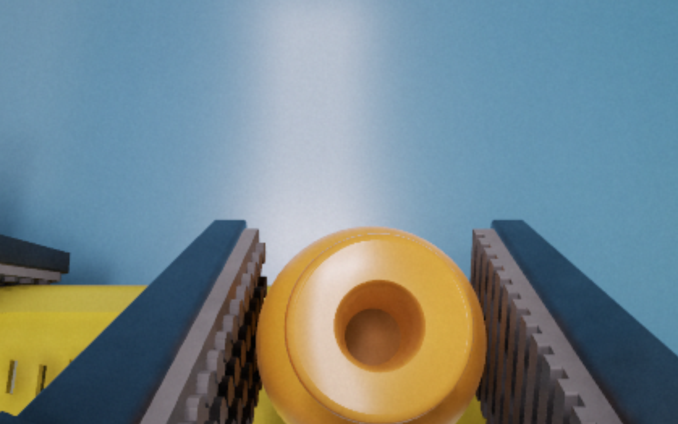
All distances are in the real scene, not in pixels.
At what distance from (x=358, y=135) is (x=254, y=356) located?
11.0 centimetres

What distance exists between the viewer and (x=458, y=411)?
3.00 inches

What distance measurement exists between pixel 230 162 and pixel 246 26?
4.2 cm

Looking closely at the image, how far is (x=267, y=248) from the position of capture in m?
0.179

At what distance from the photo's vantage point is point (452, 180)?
18.2 cm

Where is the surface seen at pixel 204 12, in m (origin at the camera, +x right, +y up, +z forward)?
(-0.040, 0.059, 0.196)

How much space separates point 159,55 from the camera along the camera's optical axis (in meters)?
0.193

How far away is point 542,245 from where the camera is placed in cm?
8.4

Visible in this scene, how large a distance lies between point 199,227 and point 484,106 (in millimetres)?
87

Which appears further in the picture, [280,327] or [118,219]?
[118,219]

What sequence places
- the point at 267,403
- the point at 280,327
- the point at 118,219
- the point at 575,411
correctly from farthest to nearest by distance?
1. the point at 118,219
2. the point at 267,403
3. the point at 280,327
4. the point at 575,411

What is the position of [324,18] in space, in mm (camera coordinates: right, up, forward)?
(-4, 57, 195)

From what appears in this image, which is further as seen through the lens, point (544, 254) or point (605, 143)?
point (605, 143)

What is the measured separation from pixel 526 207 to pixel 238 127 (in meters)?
0.084

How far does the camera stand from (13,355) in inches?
5.64

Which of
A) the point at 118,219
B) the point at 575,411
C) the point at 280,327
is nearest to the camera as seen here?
the point at 575,411

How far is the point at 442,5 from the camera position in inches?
7.69

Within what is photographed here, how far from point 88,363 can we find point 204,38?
15.3 cm

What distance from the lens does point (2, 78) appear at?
0.192 m

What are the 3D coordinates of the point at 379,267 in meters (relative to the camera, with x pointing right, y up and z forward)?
(0.004, -0.005, 0.061)

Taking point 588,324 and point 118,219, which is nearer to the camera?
point 588,324

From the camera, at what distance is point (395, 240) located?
6.2 centimetres

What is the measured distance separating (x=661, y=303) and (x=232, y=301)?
140mm
